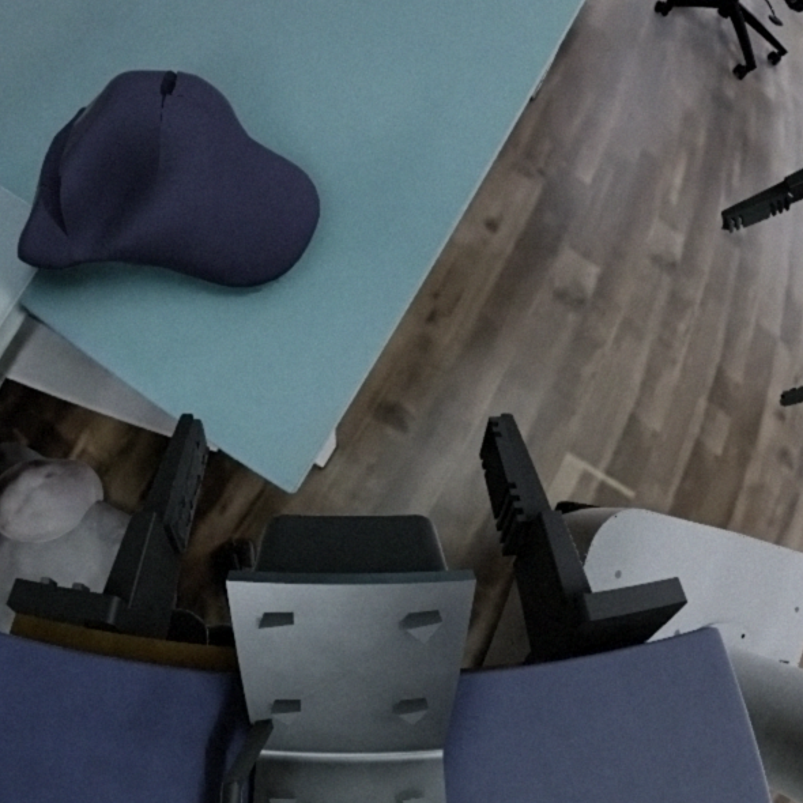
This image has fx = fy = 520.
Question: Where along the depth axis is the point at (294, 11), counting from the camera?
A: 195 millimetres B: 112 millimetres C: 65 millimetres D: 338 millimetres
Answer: D

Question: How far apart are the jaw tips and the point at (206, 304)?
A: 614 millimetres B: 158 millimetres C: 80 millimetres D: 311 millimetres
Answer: B

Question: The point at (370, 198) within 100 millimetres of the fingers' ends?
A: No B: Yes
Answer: A

